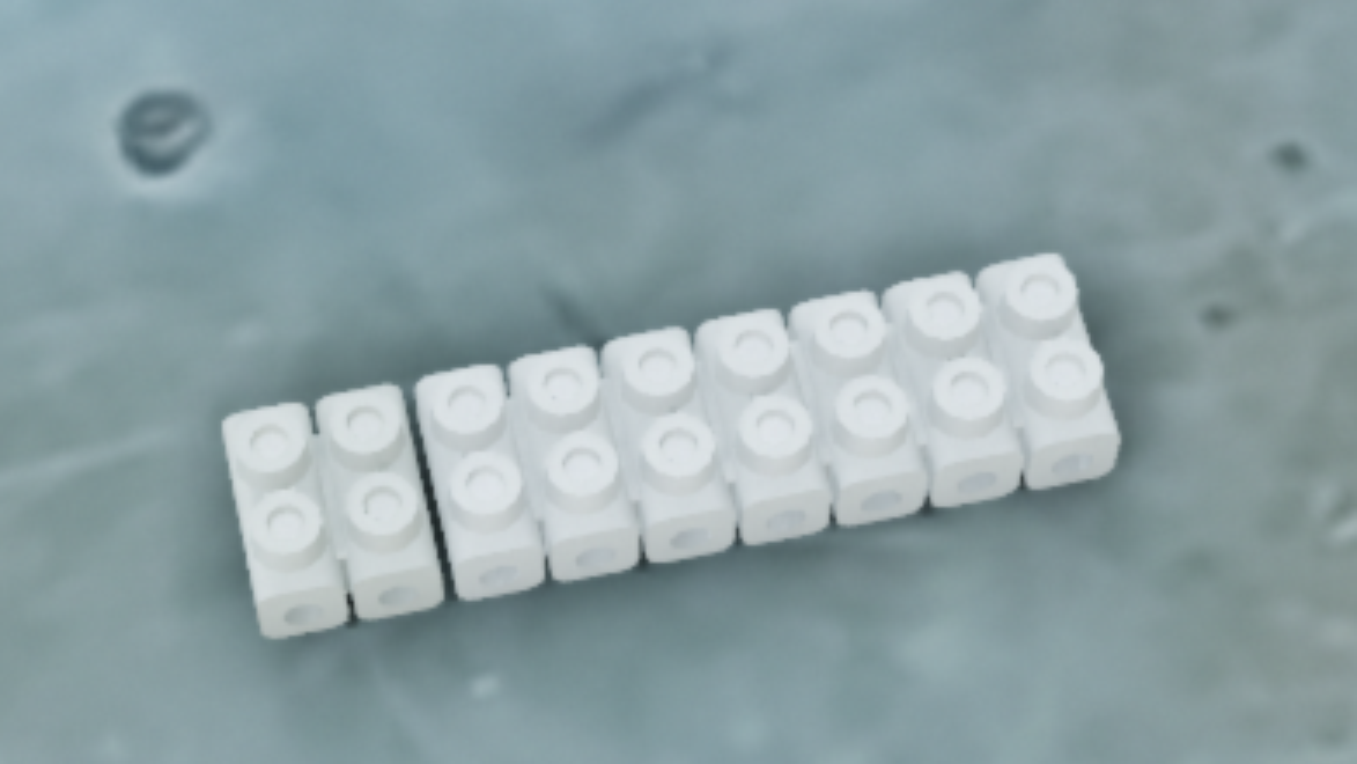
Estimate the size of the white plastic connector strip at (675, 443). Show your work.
True span ≈ 7.5 cm
Endpoints: (434, 491), (1099, 360)
Span in the image = √((1099 - 434)² + (491 - 360)²) = 678 px
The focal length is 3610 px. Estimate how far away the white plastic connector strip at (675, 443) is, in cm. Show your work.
Depth = focal length × true span / span in the image = 3610 × 7.5 / 678 = 39.9 cm
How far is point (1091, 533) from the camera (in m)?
0.404
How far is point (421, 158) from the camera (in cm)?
43.4
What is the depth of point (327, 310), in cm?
42.6
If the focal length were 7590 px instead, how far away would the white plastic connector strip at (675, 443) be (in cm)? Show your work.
Depth = focal length × true span / span in the image = 7590 × 7.5 / 678 = 84.0 cm
